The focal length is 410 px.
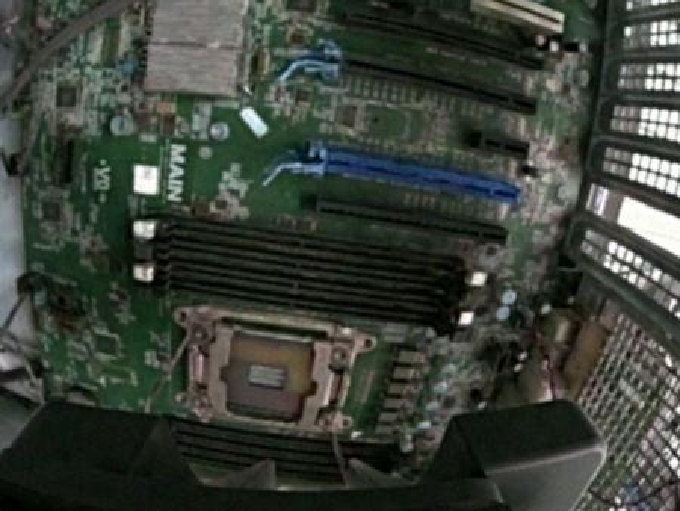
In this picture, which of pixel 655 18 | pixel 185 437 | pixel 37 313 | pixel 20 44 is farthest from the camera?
pixel 185 437

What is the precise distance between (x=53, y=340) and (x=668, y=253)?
1.012 feet

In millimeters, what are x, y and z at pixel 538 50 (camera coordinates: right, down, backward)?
(94, -92, -159)

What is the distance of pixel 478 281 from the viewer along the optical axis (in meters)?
0.178

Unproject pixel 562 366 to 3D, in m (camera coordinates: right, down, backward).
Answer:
(0.127, 0.064, -0.206)

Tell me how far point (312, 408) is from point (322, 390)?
0.046 ft

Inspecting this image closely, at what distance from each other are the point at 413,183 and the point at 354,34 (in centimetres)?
6.8

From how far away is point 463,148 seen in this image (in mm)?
175

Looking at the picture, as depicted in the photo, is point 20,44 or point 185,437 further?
point 185,437

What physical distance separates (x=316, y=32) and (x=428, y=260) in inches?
4.42

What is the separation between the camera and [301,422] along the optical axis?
8.48 inches

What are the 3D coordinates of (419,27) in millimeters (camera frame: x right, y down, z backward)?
(34, -91, -147)

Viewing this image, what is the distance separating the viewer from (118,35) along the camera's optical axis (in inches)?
5.73

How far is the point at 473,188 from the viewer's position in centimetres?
17.8

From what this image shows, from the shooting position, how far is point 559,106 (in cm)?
17.0

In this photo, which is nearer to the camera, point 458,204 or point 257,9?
point 257,9

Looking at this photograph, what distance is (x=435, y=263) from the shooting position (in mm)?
189

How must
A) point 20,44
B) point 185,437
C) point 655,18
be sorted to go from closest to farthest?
1. point 655,18
2. point 20,44
3. point 185,437

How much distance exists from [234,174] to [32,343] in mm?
181

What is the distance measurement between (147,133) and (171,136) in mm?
12

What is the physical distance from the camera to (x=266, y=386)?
0.211 metres

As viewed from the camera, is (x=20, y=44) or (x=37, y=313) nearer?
(x=20, y=44)

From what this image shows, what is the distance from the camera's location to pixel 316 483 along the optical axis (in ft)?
0.805
